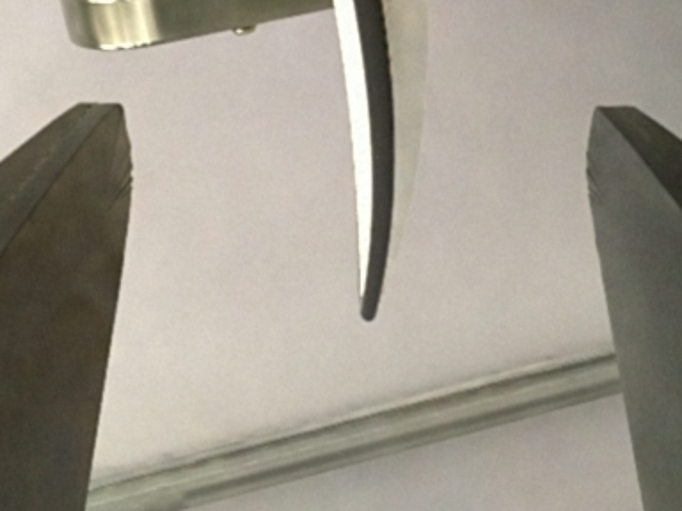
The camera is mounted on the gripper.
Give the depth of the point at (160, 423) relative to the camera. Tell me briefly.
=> Depth: 1026 mm.
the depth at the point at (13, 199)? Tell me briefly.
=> It's roughly 114 mm from the lens.
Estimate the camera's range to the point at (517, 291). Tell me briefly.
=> I'd say 1029 mm.
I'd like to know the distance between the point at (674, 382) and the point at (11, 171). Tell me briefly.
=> I'd say 64 mm.
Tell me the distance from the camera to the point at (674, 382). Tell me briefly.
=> The point at (674, 382) sits about 115 mm away.
